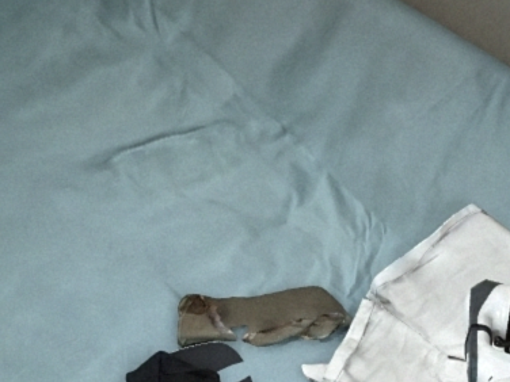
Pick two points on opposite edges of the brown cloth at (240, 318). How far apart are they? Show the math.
Actual size ≈ 30.9 cm
Edge pixels: (177, 323), (347, 312)
Size in pixels = √((347 - 177)² + (323 - 312)²) = 170 px
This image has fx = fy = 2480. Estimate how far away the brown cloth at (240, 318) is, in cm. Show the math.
Distance = focal length × actual size / size in pixels = 2480 × 30.9 / 170 = 450.8 cm
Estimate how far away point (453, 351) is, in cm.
447.8
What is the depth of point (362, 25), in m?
4.898
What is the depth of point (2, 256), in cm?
462.0
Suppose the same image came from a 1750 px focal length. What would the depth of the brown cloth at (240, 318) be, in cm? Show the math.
Distance = focal length × actual size / size in pixels = 1750 × 30.9 / 170 = 318.1 cm
